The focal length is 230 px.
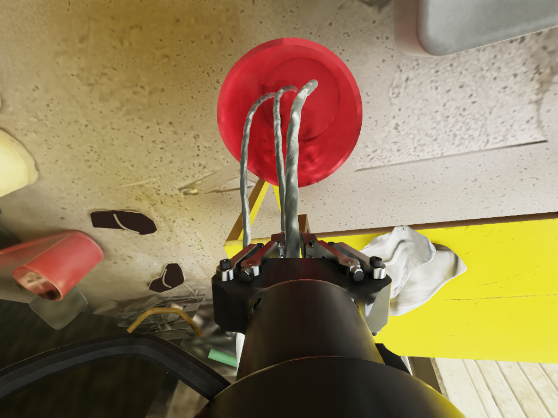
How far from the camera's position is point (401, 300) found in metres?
0.37

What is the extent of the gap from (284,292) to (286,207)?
0.467ft

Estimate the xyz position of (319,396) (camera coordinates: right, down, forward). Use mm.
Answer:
(7, 31, 38)

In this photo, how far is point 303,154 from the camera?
729mm

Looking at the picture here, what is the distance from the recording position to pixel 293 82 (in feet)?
2.39

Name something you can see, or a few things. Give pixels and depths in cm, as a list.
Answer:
- long grey rod (291, 186): 23.2 cm
- green pipe (232, 361): 80.6 cm

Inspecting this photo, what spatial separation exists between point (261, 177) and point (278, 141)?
19.1cm

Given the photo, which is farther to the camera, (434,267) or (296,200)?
(434,267)

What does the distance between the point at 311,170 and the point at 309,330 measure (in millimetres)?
586

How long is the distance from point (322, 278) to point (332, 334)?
55mm

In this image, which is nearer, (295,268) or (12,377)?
(12,377)

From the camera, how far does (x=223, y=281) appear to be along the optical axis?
4.57 inches

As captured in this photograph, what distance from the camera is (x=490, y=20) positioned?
40.9 centimetres

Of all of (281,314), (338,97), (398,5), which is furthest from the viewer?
(338,97)

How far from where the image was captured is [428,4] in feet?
1.35

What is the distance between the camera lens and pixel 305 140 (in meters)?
0.81

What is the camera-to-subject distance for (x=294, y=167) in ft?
0.79

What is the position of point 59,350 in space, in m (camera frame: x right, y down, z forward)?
(-0.047, 0.030, 0.049)
